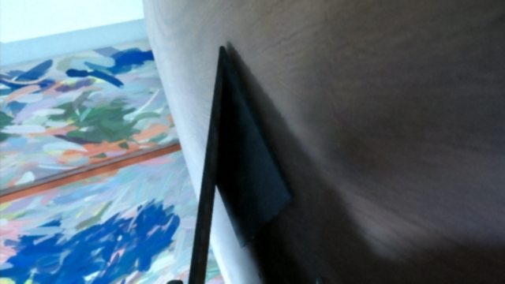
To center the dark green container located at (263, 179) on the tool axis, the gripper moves zero centimetres right and one centimetre up.
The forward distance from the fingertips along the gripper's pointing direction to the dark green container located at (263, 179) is five centimetres.
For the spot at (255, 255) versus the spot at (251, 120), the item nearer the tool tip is the spot at (251, 120).
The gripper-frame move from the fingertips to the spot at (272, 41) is one centimetre right, seven centimetres up and three centimetres forward.
